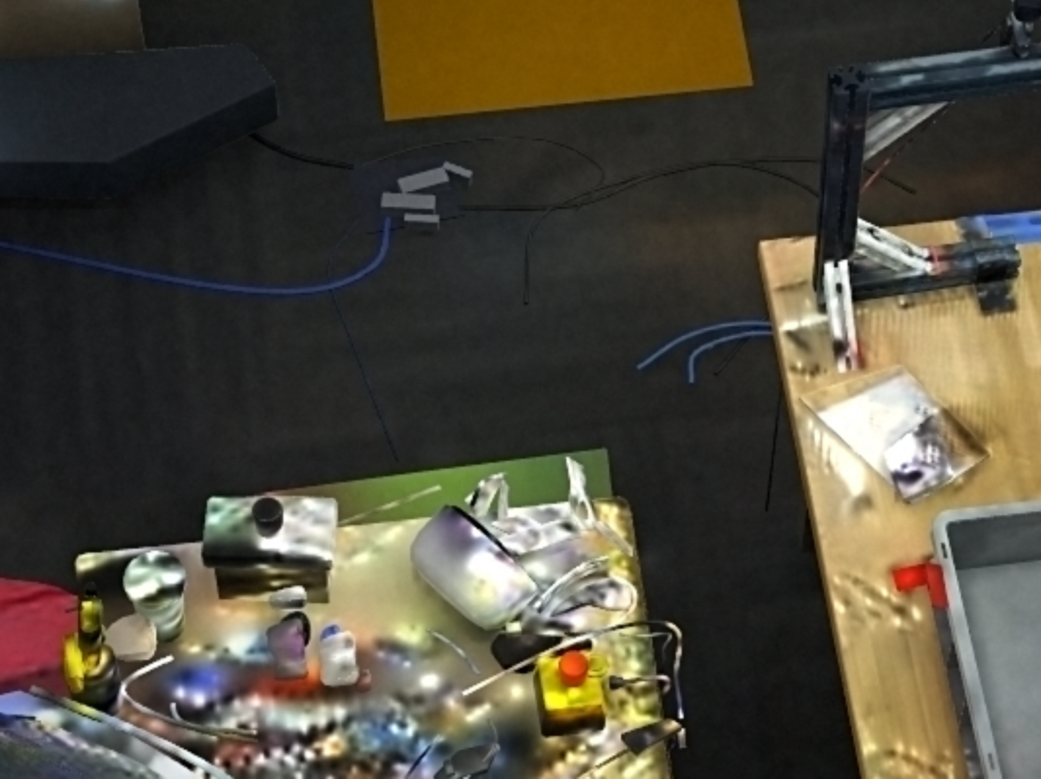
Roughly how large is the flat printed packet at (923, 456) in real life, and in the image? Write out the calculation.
Real span ≈ 7.8 cm
Edge pixels: (888, 473), (943, 448)
Span in the image = sqrt((943 - 888)^2 + (473 - 448)^2) = 60 px
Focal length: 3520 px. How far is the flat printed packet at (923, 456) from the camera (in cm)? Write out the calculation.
Depth = focal length * real span / span in the image = 3520 * 7.8 / 60 = 457.6 cm
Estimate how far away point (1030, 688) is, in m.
4.287
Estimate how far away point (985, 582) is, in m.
4.365
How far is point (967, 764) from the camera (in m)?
4.223
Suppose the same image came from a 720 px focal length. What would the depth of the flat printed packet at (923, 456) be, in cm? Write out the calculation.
Depth = focal length * real span / span in the image = 720 * 7.8 / 60 = 93.6 cm
